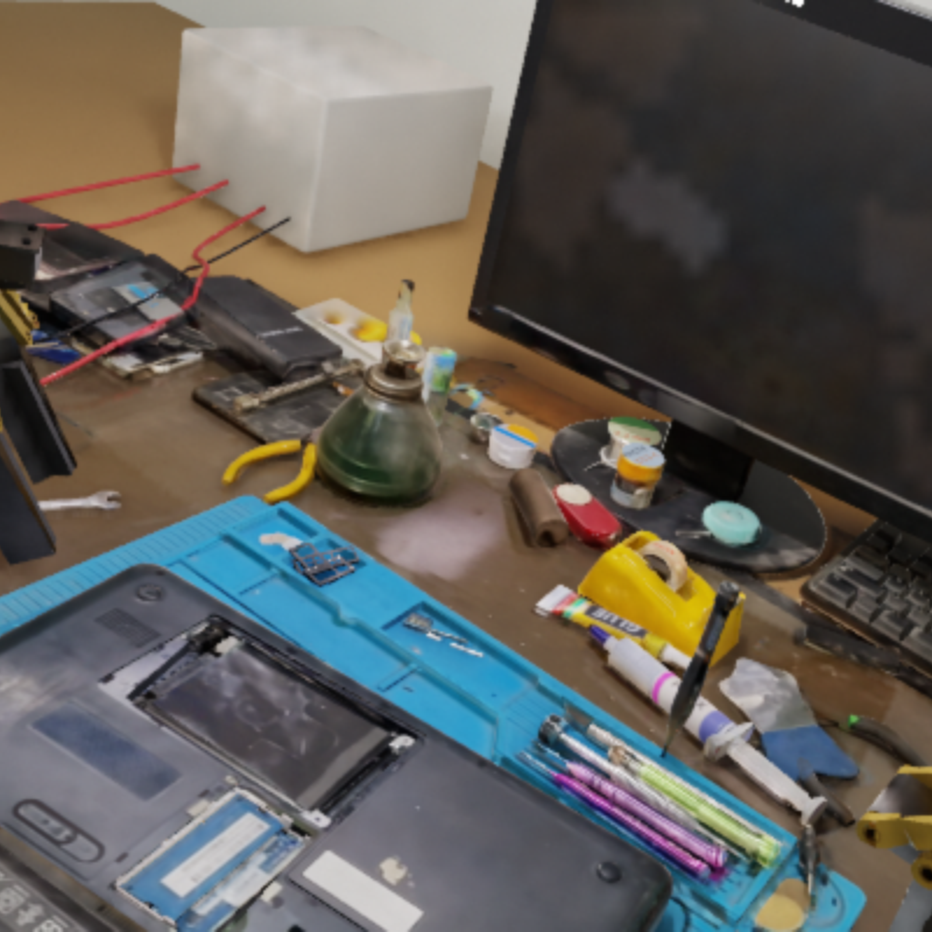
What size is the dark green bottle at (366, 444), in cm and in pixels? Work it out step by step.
Physical size ≈ 8.4 cm
Opposite edges: (319, 433), (442, 462)
Apparent size = √((442 - 319)² + (462 - 433)²) = 126 px
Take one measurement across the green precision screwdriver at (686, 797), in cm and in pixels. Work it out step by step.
Physical size ≈ 10.4 cm
Opposite edges: (610, 747), (775, 857)
Apparent size = √((775 - 610)² + (857 - 747)²) = 198 px
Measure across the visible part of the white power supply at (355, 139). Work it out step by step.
Physical size ≈ 29.7 cm
Opposite edges: (175, 126), (479, 149)
Apparent size = √((479 - 175)² + (149 - 126)²) = 305 px
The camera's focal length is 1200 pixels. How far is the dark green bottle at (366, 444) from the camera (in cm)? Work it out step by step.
Distance = focal length · physical size / apparent size = 1200 · 8.4 / 126 = 80.0 cm
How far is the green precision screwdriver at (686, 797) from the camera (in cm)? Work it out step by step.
Distance = focal length · physical size / apparent size = 1200 · 10.4 / 198 = 63.0 cm
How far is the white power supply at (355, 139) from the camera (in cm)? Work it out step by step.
Distance = focal length · physical size / apparent size = 1200 · 29.7 / 305 = 116.9 cm
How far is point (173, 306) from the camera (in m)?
0.916
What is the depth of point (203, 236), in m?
1.114
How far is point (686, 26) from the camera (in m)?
0.768
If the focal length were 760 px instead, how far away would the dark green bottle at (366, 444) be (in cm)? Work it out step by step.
Distance = focal length · physical size / apparent size = 760 · 8.4 / 126 = 50.7 cm
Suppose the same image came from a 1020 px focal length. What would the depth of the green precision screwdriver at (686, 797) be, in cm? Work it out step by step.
Distance = focal length · physical size / apparent size = 1020 · 10.4 / 198 = 53.6 cm
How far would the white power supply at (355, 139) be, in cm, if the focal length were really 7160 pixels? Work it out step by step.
Distance = focal length · physical size / apparent size = 7160 · 29.7 / 305 = 697.2 cm
